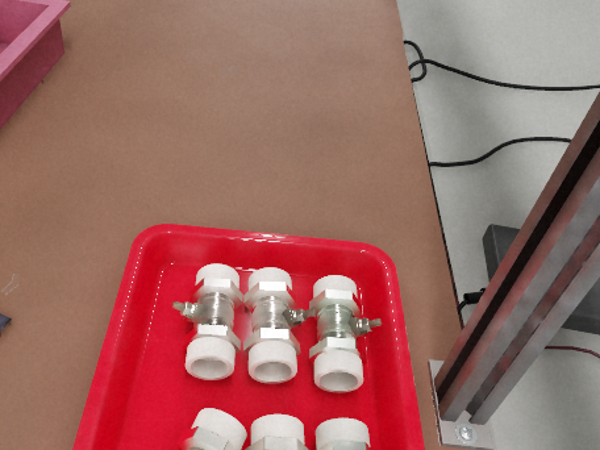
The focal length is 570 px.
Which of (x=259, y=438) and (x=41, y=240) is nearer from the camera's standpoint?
(x=259, y=438)

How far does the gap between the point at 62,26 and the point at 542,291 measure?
0.842 meters

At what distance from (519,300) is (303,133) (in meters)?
0.453

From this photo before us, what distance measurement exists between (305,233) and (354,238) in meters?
0.056

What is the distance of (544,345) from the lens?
1.401 ft

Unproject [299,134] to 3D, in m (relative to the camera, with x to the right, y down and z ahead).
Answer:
(-0.002, -0.124, 0.782)

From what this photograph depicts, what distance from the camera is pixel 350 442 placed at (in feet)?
1.442

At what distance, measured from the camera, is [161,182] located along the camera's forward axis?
26.74 inches

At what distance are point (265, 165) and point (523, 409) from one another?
0.392 metres

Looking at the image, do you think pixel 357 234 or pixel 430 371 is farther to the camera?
pixel 357 234

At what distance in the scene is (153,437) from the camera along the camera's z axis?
0.463 meters

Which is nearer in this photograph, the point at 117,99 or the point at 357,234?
the point at 357,234

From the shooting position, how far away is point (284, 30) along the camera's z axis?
98.9cm

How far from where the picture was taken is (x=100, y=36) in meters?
0.901

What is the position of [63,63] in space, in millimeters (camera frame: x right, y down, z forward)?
(-356, -243, 832)

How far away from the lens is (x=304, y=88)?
86.6 cm

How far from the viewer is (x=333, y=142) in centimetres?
77.9
